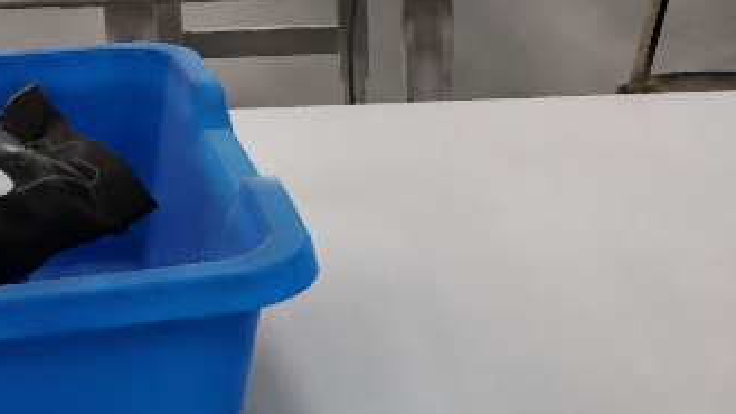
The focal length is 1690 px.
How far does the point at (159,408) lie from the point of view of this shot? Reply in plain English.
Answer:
The depth is 44.2 centimetres.
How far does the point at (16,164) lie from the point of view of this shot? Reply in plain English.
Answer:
The depth is 53.8 centimetres.
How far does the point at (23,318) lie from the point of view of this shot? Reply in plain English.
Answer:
The depth is 40.5 centimetres.
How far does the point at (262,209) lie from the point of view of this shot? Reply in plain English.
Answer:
The depth is 46.0 centimetres.
